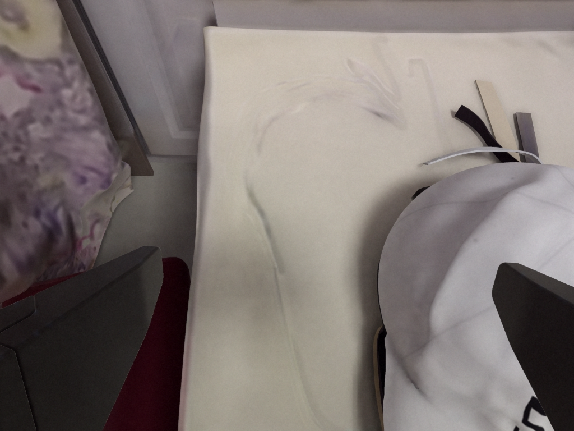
> In the direction the gripper is pointing, how far off is the grey strip at [522, 117] in cm? Number only.
36.8
> How far is the dark strap at [480, 128] from where the fingertips are in cm? Number only.
39.4
> sideways offset the beige strip at [500, 125] vs gripper
Give it in cm. Number only. Use signs: + is right.
20.7
> Check whether the grey strip at [522, 117] lies right of the TCP. Reply YES or NO.
YES
> Distance the end effector must still advance to draw level with the beige strip at [500, 125] in cm? Number only.
36.1
> how far to strafe and how far to raise or lower to aim at point [477, 380]
Give it in cm. Number only. Count right and down as positive.
(9.8, 12.8)
> How much left-right adjustment before the fingers are lined up with point [231, 228] in cm? Number only. Use signs: + is right.
-6.8
> How far should the end effector advance along its axis to be level with point [306, 229] in cm? Number only.
26.4
